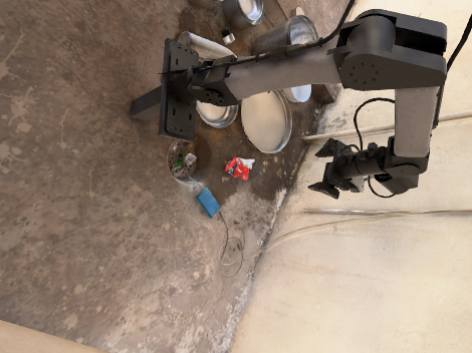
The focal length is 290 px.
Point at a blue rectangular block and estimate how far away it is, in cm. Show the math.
Position in the image: (208, 203)
Edge pixels: (200, 191), (215, 213)
Size in pixels = sqrt((215 - 200)**2 + (213 - 191)**2) = 27 px
Actual size ~ 8.8 cm
Distance = focal length * actual size / size in pixels = 290 * 8.8 / 27 = 94.5 cm
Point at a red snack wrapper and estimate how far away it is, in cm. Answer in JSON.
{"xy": [239, 164], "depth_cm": 101.6}
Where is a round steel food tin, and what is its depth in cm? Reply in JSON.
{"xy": [235, 15], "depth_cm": 94.8}
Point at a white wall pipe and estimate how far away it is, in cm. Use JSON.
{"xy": [470, 114], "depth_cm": 86.3}
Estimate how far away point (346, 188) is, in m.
0.678
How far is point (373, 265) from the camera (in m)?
0.792
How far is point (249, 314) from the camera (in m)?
0.933
